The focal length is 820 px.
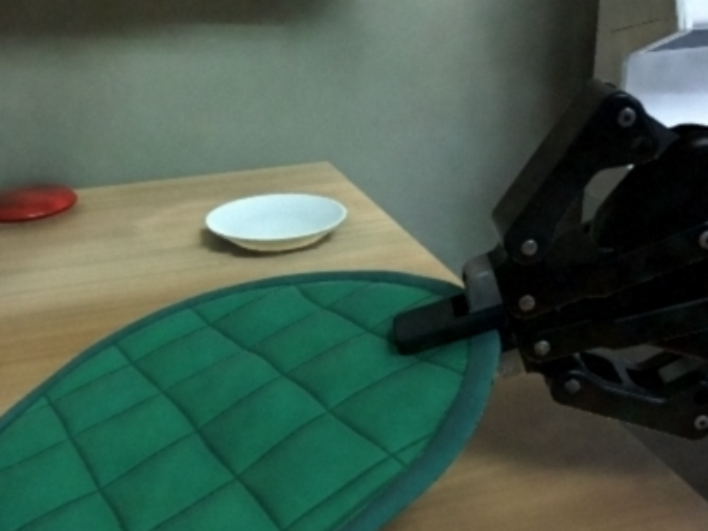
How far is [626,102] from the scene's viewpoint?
0.24 m

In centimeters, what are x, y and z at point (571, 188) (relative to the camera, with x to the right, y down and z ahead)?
(6.5, -2.3, 24.6)

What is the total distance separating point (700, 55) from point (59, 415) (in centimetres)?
57.7

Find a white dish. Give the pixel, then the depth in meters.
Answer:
[277,225], 0.559 meters

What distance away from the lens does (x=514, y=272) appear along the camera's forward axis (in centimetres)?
26.2

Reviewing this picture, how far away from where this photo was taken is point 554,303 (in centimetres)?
26.0

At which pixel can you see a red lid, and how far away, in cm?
(23, 196), 61.8 cm

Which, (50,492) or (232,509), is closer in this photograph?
(232,509)

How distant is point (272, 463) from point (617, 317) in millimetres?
117

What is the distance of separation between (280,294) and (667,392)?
15.7 cm

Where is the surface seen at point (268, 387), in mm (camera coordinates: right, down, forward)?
(-29, 42, 277)

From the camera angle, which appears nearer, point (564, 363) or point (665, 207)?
point (665, 207)

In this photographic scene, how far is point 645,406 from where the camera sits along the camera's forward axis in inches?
10.83

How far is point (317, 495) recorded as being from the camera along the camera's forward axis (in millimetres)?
220

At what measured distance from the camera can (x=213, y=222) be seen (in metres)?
0.54

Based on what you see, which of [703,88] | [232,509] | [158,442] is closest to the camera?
[232,509]

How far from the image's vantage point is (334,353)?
0.931 feet

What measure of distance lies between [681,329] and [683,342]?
1.3cm

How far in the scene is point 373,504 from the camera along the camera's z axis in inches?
8.27
